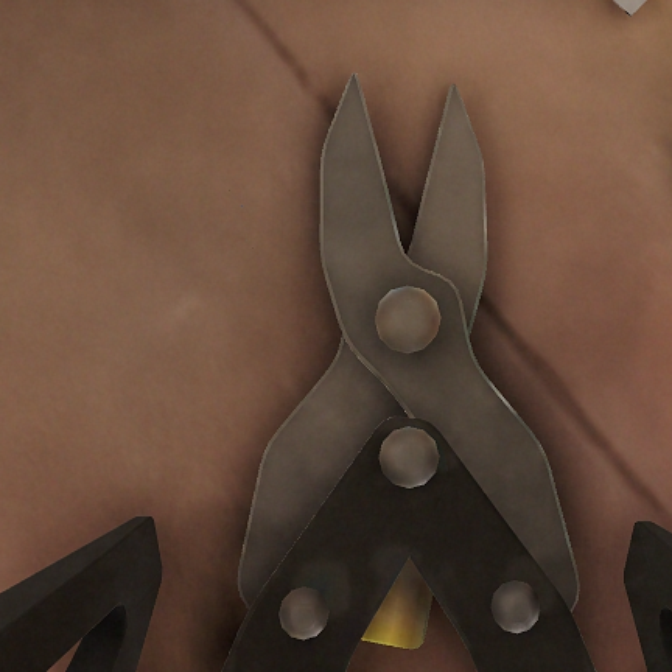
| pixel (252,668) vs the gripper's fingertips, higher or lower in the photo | lower |
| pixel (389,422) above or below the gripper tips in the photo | above |
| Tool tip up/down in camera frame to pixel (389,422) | up |
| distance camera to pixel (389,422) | 111 millimetres |
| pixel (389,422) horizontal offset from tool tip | 1 millimetre to the left |
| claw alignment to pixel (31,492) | 71 millimetres to the left / 5 millimetres up |
